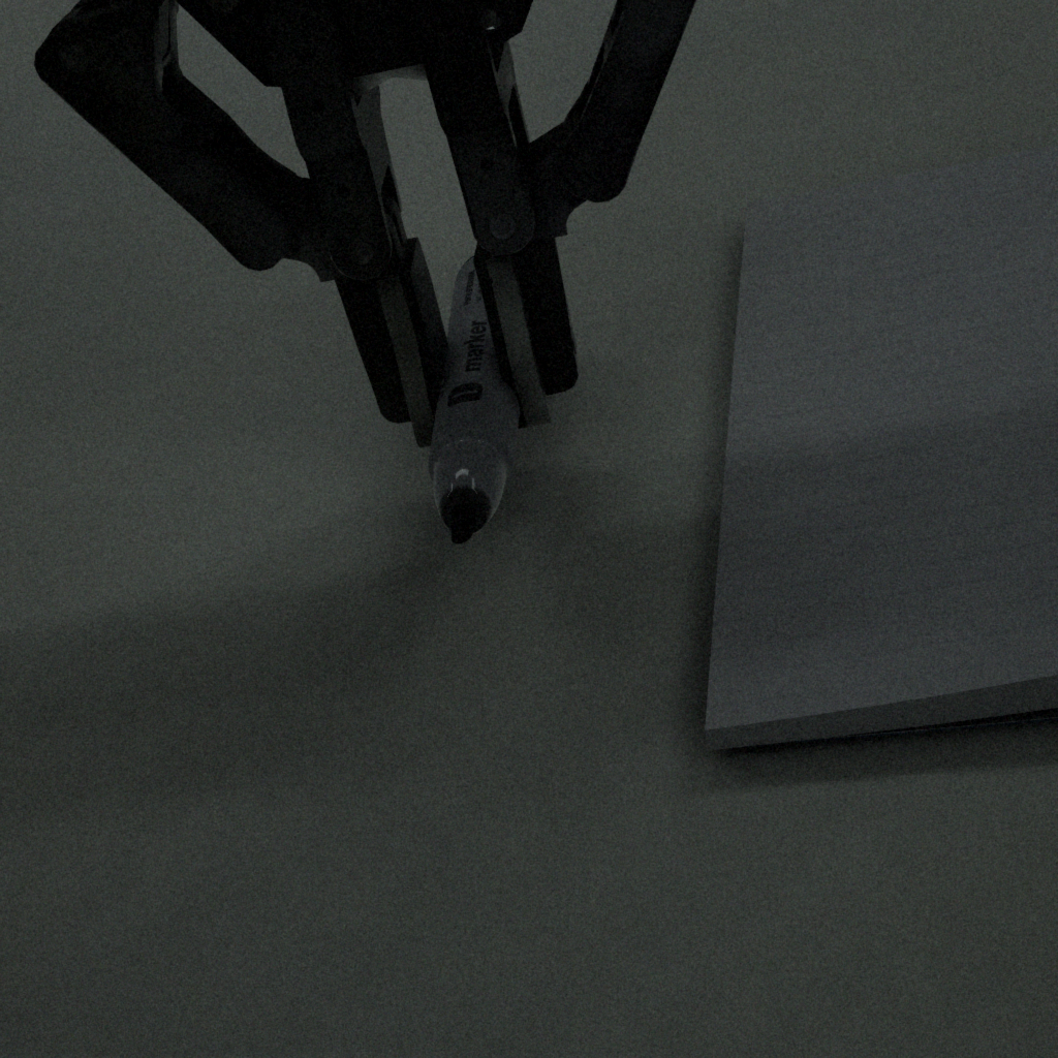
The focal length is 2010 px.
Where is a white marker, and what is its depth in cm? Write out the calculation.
Position in the image: (486, 449)
Edges: (439, 396), (519, 408)
Size in the image = √((519 - 439)² + (408 - 396)²) = 81 px
Actual size ≈ 1.6 cm
Distance from the camera = focal length · actual size / size in the image = 2010 · 1.6 / 81 = 39.7 cm
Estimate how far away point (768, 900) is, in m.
0.28
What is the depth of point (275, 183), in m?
0.39
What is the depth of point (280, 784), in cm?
33.6
